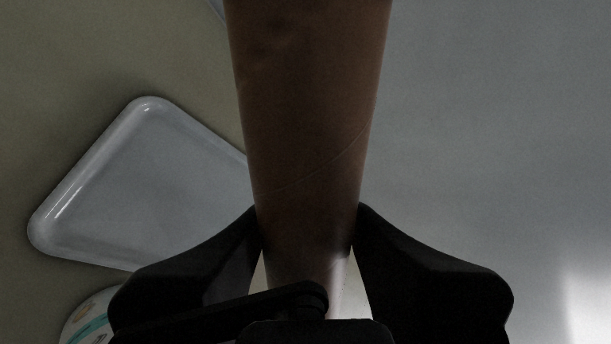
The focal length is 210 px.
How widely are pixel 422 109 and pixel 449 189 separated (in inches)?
7.14

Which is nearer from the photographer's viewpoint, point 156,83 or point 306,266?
point 306,266

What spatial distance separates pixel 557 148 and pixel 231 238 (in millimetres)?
366

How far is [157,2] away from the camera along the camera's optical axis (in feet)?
0.885

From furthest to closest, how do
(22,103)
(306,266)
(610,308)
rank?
(610,308) → (22,103) → (306,266)

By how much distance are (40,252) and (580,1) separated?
514mm

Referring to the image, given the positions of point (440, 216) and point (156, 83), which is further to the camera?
point (440, 216)

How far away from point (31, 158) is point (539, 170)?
1.882 feet

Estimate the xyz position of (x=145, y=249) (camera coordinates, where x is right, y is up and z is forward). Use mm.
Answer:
(-200, -97, 263)

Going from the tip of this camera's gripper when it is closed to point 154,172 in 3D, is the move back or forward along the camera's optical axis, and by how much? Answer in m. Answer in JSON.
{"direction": "forward", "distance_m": 0.147}

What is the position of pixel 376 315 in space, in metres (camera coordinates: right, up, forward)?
(0.028, -0.056, 0.083)

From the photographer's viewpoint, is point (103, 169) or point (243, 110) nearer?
point (243, 110)

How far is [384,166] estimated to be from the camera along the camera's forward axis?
0.417m

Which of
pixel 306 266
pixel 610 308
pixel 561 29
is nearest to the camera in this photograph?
pixel 306 266

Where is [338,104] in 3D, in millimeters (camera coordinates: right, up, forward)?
(9, 18, 57)

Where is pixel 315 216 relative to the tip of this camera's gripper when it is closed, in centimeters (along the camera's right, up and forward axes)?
(0.4, 1.1, -4.5)

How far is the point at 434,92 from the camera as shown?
0.262 m

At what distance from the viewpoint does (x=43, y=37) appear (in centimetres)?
20.6

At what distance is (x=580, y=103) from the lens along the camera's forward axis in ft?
0.673

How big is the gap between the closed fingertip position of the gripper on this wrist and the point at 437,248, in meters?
0.624

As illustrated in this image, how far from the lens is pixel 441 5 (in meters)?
0.198

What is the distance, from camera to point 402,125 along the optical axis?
1.056 ft

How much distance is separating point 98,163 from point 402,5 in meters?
0.359

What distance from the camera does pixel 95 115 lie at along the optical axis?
233mm

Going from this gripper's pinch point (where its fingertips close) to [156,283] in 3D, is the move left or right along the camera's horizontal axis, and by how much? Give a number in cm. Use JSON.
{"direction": "left", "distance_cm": 3.5}

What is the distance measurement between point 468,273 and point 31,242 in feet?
1.084

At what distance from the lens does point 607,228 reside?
0.969 feet
